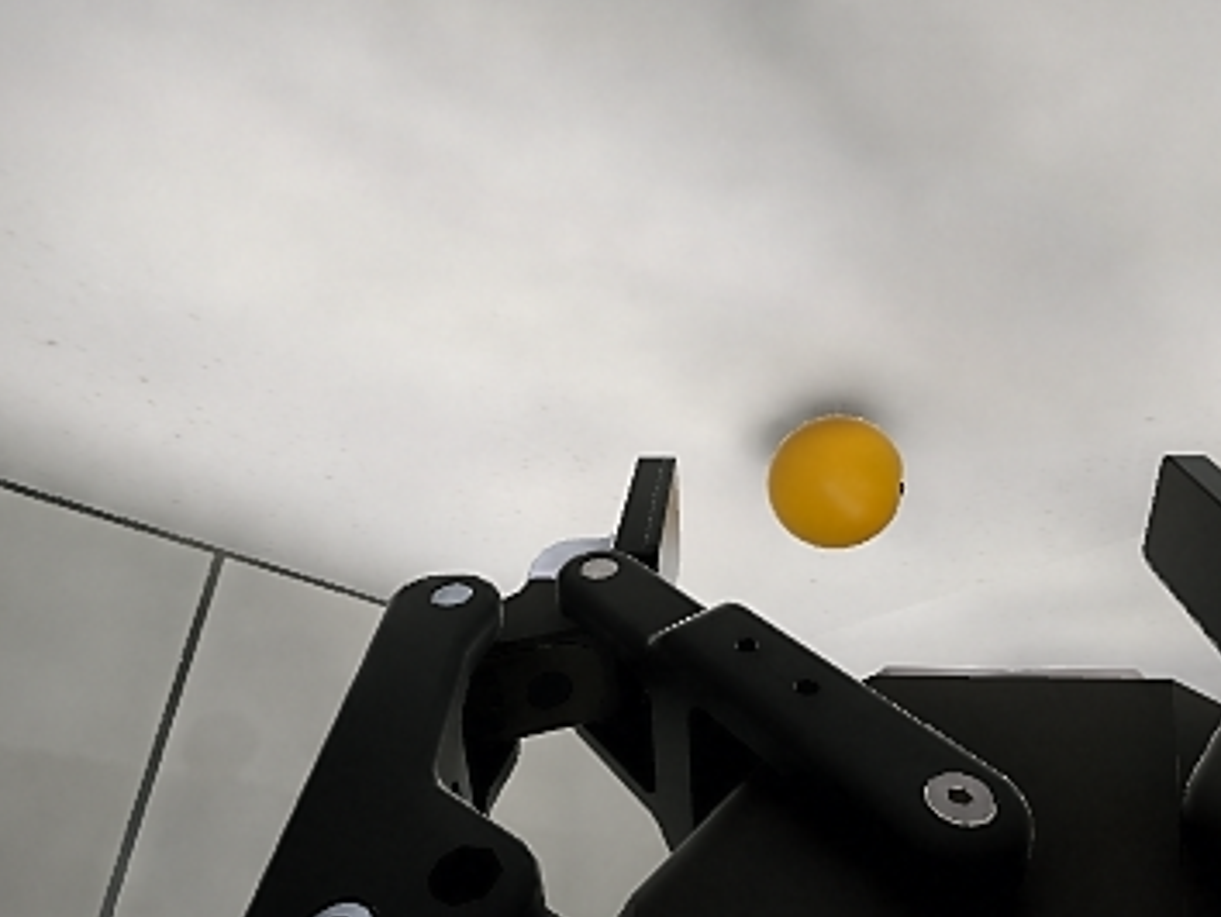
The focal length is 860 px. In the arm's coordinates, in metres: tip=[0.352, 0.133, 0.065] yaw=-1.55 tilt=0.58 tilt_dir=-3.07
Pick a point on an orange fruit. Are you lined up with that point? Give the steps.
Orange fruit: pixel (829, 494)
Going straight down, the gripper lands at: (834, 48)
Offset right in the picture ≈ 0.009 m
Offset up in the picture ≈ -0.166 m
Picture right, in the arm's axes = (cos(yaw), sin(yaw)) = (cos(-1.55), sin(-1.55)) = (0.021, -1.000)
Picture up, in the arm's axes = (-sin(yaw), cos(yaw)) = (1.000, 0.021)
Move = offset right · picture right + offset up · picture up = 0.009 · (0.021, -1.000) + (-0.166) · (1.000, 0.021) = (-0.166, -0.012) m
Goal = tip + move = (0.352, 0.133) + (-0.166, -0.012) = (0.186, 0.121) m
Length of the move = √((-0.166)² + (-0.012)²) = 0.166 m
Lined up (within 0.02 m)? 0.166 ≥ 0.02, so no
